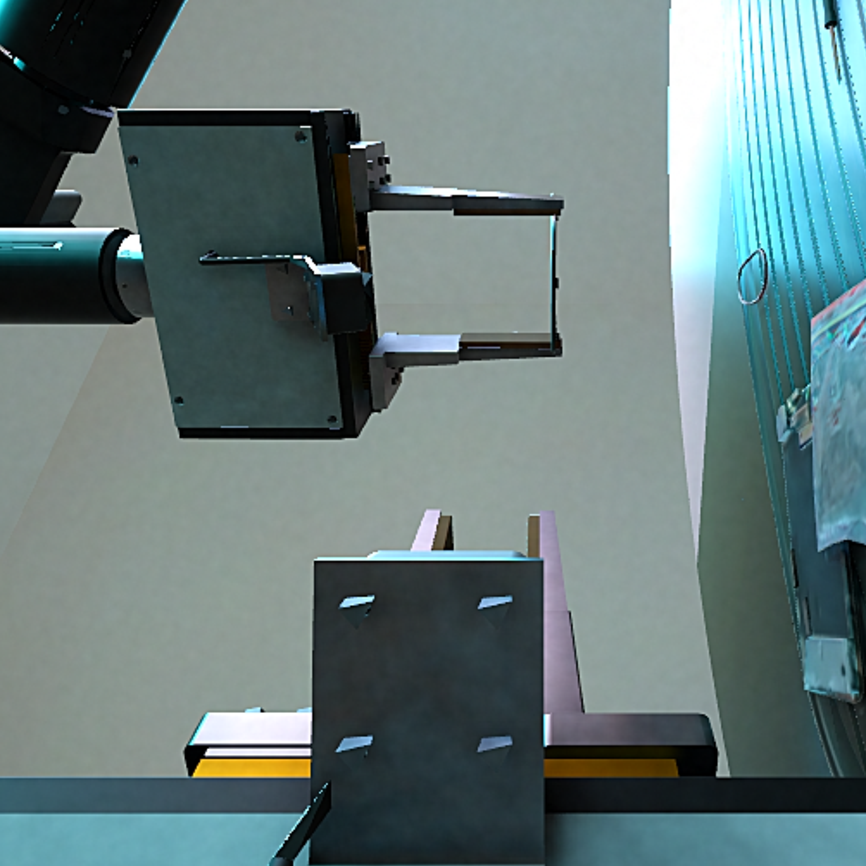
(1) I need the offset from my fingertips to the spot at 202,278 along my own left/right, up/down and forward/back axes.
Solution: Left by 0.130m, up by 0.036m, forward by 0.146m.
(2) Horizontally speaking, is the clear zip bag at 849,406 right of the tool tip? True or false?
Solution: True.
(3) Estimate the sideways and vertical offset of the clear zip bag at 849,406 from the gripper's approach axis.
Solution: Right by 0.140m, down by 0.010m.
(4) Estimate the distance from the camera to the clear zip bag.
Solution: ~0.308m.
